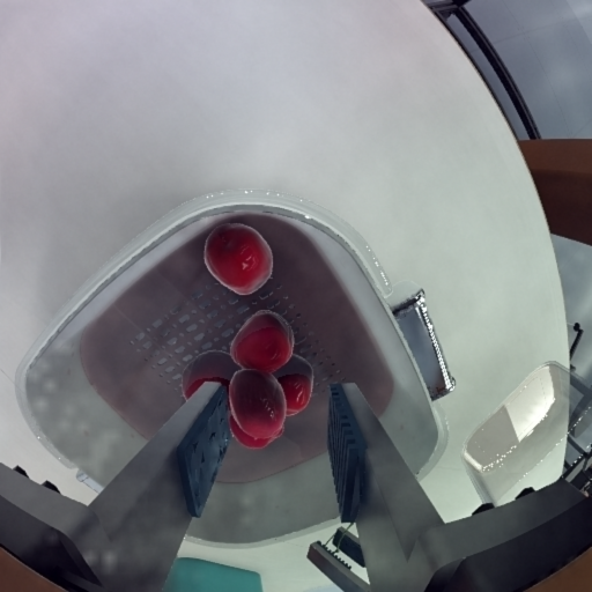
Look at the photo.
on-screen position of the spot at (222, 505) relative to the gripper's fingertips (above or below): Below.
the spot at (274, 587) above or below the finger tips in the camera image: Below.
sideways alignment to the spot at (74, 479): Left: 22.1 centimetres.
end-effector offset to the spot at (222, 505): Left: 3.9 centimetres, down: 9.0 centimetres, forward: 4.2 centimetres.
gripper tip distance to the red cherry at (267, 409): 1.4 centimetres.
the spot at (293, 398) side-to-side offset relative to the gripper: Right: 0.4 centimetres.
